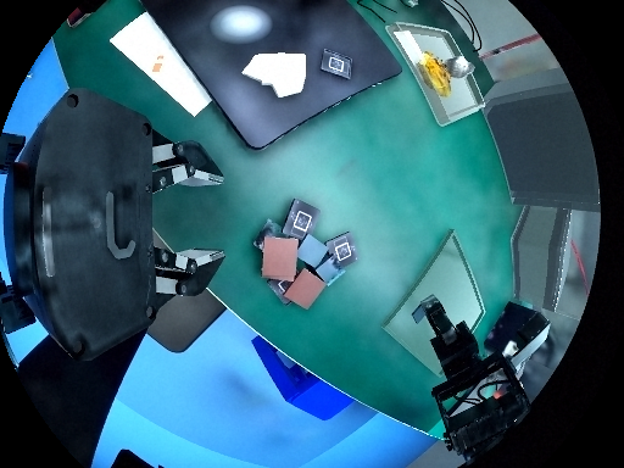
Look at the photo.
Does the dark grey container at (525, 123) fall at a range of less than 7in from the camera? No.
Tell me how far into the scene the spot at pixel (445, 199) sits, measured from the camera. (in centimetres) 33.4cm from the camera.
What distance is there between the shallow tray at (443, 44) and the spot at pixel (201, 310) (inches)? About 43.1in, straight-line.
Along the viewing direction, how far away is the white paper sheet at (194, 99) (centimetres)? Close to 19.0cm.
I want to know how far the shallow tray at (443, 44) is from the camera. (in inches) It's 12.0in away.
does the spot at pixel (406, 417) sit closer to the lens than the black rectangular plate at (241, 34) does No.
